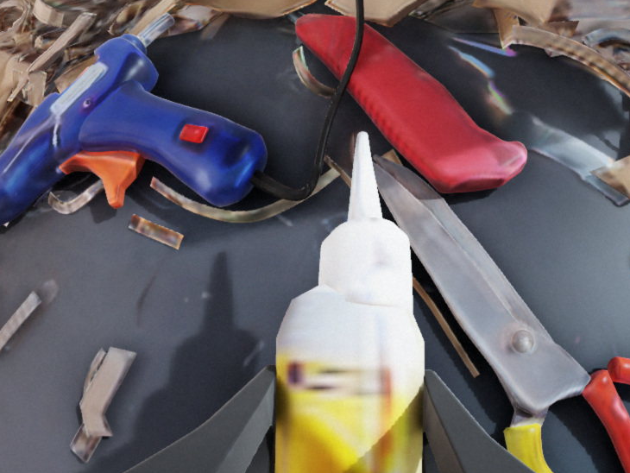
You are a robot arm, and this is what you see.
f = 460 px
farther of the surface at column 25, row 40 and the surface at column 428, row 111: The surface at column 25, row 40
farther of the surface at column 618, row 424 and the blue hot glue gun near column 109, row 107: The blue hot glue gun near column 109, row 107
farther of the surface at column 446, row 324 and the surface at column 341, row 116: The surface at column 341, row 116
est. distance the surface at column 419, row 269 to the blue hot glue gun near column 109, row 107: 140 mm
